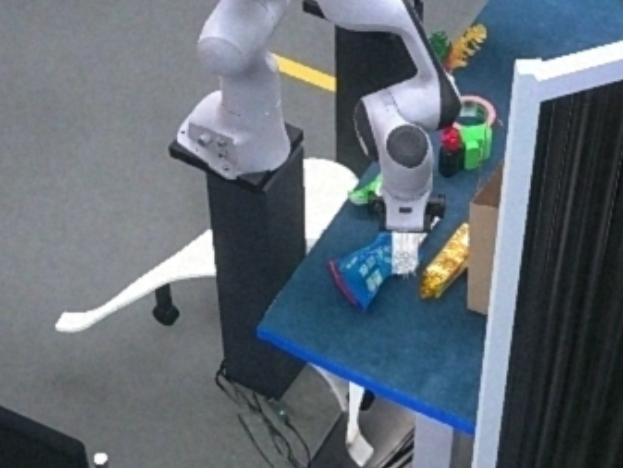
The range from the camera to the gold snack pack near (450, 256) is 2.7 metres.
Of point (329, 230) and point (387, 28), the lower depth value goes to point (387, 28).
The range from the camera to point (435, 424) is 2.8 metres.
